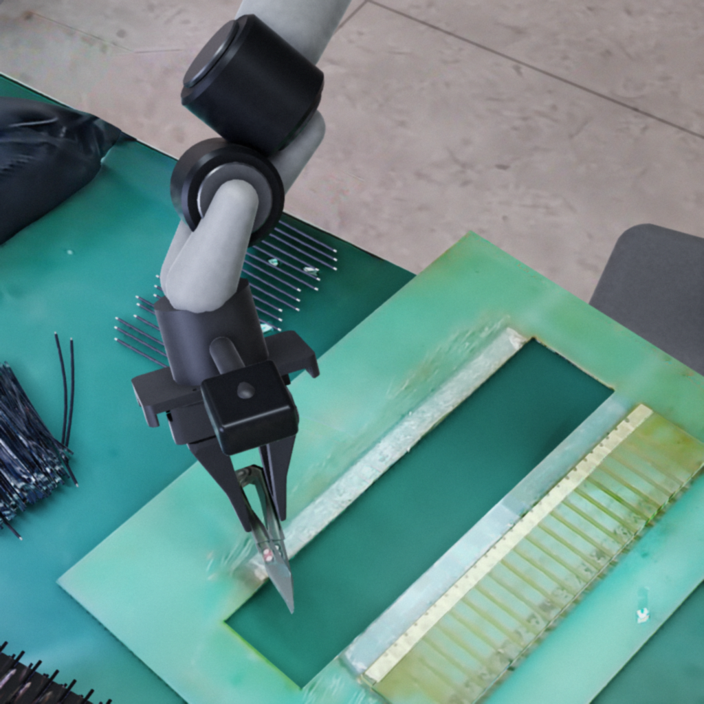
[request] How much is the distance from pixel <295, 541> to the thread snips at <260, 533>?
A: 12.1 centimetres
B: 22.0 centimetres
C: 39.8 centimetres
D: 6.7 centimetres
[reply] D
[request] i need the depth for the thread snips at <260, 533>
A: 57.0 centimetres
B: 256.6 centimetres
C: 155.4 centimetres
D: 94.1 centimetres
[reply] D
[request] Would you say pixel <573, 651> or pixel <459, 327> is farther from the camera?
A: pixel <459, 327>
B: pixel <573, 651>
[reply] A
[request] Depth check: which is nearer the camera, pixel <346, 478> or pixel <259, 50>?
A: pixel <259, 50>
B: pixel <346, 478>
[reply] A
